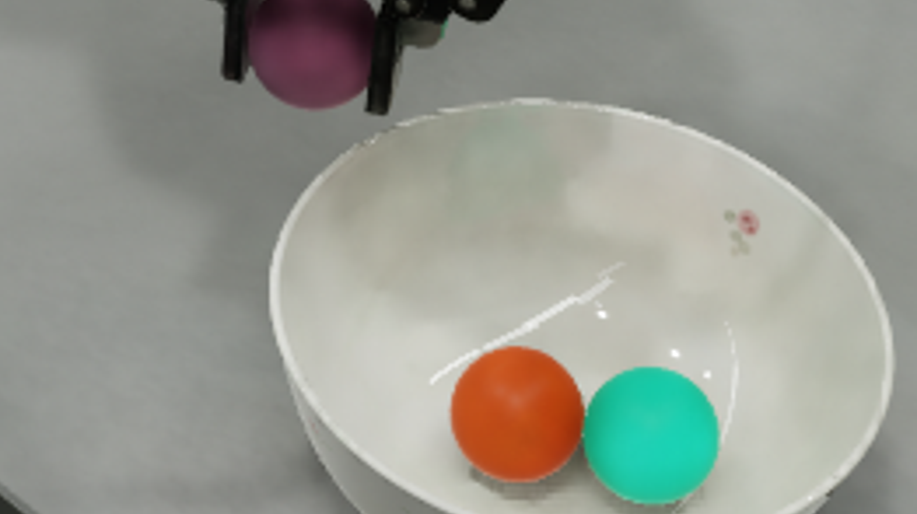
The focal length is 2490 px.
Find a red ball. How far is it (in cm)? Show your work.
Location: (523, 414)
Opposite edges: (448, 414), (584, 414)
Apparent size = 584 - 448 = 136 px
Physical size ~ 4.0 cm
Depth = focal length * physical size / apparent size = 2490 * 4.0 / 136 = 73.2 cm
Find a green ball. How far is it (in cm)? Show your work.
Location: (628, 417)
Opposite edges: (581, 435), (720, 435)
Apparent size = 720 - 581 = 139 px
Physical size ~ 4.0 cm
Depth = focal length * physical size / apparent size = 2490 * 4.0 / 139 = 71.7 cm
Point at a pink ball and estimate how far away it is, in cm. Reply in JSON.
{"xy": [288, 50], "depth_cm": 71.5}
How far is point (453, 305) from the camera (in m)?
0.783
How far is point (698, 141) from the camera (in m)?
0.769
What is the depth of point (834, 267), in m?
0.736
